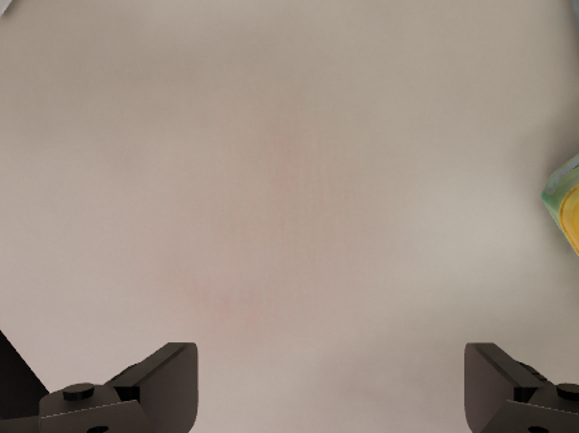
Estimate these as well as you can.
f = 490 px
Prompt: What distance is the point at x=26, y=368 from the camera at?
Response: 0.377 meters

Prompt: Give the depth of the point at x=94, y=281 relative to the camera.
Response: 0.310 meters

Prompt: How far away does the point at x=446, y=405 sit from the point where this was shot?
Response: 0.303 meters

Prompt: please estimate depth for the point at x=572, y=180
Response: 0.241 meters

Prompt: the depth at the point at x=114, y=1?
Response: 0.273 meters

